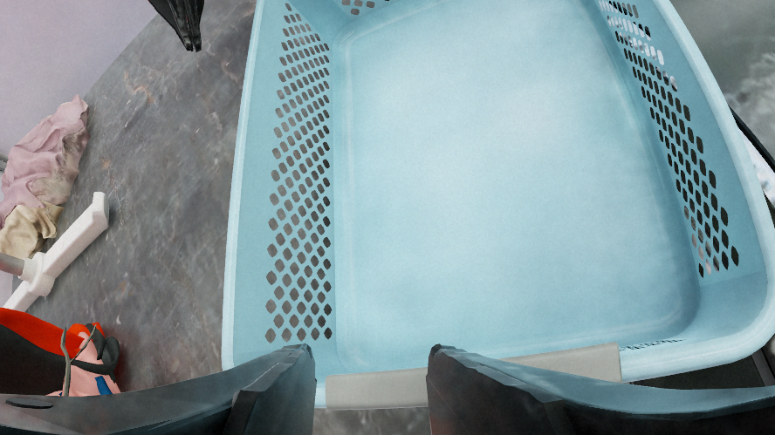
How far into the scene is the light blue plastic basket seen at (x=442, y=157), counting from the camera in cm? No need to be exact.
26cm

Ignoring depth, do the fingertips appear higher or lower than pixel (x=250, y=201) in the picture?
lower

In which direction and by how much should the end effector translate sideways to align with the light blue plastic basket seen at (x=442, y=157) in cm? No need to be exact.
5cm right

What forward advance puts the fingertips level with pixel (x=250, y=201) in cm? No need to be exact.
13cm

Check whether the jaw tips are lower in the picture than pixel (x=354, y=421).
no

